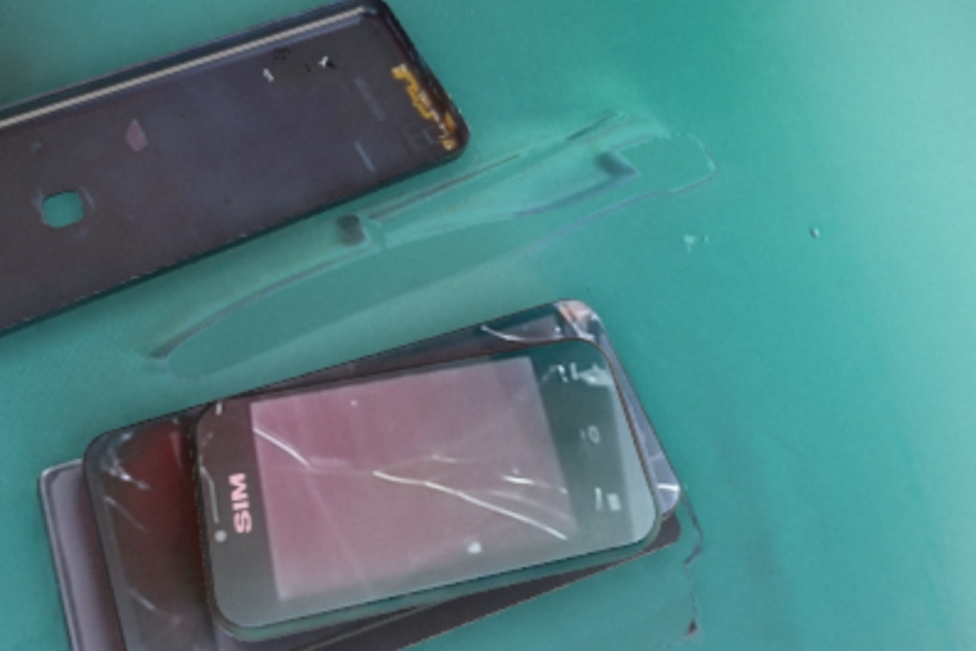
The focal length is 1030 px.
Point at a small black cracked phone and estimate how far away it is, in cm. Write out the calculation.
Location: (568, 459)
Opposite edges: (199, 528), (635, 431)
Size in pixels = √((635 - 199)² + (528 - 431)²) = 447 px
True size ≈ 11.6 cm
Depth = focal length · true size / size in pixels = 1030 · 11.6 / 447 = 26.7 cm
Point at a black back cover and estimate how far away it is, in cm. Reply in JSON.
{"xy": [126, 146], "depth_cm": 33.4}
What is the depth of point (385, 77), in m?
0.360
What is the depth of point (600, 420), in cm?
28.1
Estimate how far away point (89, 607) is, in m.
0.263
